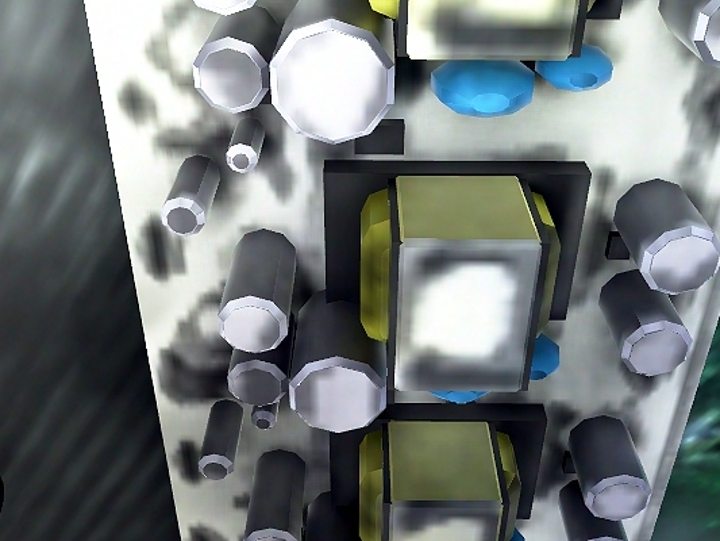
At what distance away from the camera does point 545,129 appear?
0.265 ft

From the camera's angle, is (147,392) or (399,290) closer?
(399,290)

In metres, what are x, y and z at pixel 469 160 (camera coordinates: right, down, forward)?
(0.011, -0.011, 0.083)

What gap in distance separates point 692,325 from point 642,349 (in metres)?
0.015

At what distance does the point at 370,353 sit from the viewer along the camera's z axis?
0.083 meters

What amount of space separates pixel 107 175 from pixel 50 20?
1.7cm

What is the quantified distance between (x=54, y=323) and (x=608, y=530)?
0.075 meters

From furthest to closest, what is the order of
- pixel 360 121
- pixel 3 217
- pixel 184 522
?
pixel 184 522
pixel 3 217
pixel 360 121

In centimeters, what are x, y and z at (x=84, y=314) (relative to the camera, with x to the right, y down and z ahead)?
(-3.5, 0.6, 10.0)

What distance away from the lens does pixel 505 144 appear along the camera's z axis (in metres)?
0.082

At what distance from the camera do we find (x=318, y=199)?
0.085 metres

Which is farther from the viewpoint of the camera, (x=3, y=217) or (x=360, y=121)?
(x=3, y=217)

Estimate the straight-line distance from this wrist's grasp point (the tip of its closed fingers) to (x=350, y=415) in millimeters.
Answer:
9

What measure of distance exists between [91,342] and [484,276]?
0.183 ft

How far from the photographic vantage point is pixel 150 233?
8.8 cm

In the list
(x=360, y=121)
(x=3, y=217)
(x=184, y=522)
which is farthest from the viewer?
(x=184, y=522)

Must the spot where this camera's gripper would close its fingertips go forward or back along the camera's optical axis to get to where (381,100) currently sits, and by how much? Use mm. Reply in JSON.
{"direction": "back", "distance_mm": 26}

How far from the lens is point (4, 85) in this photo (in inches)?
3.29

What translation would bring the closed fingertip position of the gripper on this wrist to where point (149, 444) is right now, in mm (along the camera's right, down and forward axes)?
(-32, 4, 21)

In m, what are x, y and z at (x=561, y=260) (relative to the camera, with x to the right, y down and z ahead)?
(0.022, -0.001, 0.086)

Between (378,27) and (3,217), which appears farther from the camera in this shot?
(3,217)

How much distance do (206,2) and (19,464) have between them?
0.081 metres

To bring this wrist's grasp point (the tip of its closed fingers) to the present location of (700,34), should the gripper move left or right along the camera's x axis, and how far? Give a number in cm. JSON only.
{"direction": "right", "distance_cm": 2.5}

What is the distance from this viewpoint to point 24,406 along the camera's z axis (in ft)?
0.354

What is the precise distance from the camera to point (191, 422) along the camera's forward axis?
10.3cm

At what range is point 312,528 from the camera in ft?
0.349
